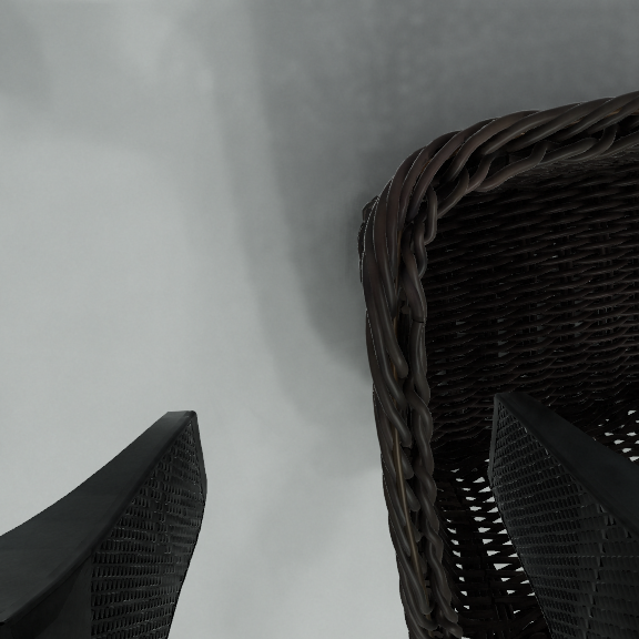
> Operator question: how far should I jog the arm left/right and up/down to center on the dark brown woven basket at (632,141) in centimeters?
right 7.7; up 5.5
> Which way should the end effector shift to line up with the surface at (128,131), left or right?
left
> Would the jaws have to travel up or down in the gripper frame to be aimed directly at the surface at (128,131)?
up
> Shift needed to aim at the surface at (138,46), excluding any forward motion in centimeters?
left 7.2; up 8.0
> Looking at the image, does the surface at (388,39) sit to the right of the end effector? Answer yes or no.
yes
